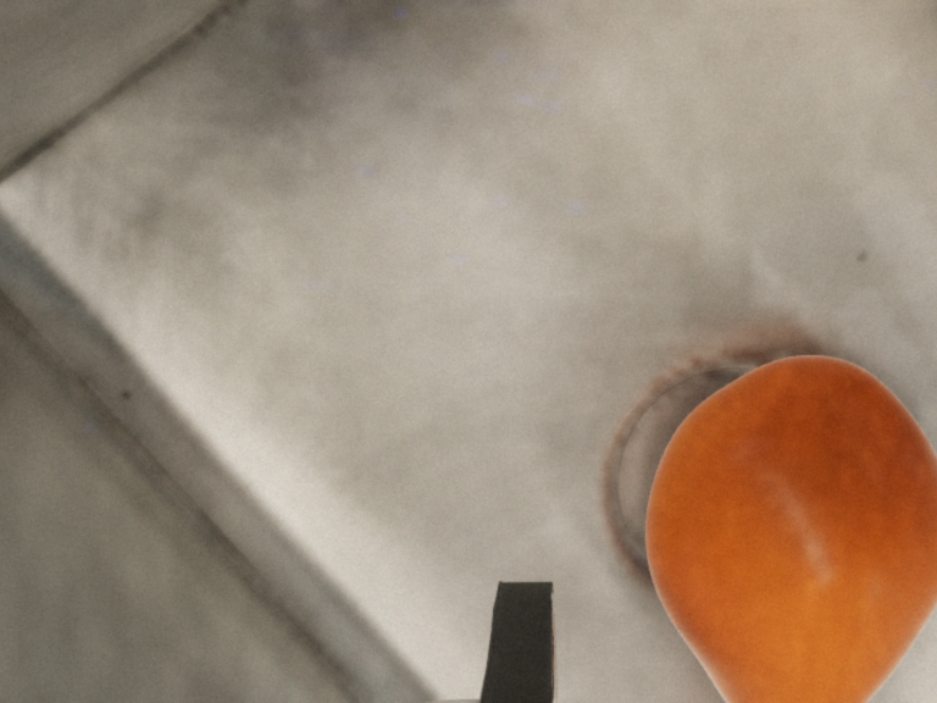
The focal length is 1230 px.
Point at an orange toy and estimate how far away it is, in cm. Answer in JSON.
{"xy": [744, 549], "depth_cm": 17.3}
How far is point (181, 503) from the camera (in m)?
0.181
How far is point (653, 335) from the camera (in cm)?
18.9
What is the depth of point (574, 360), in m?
0.188
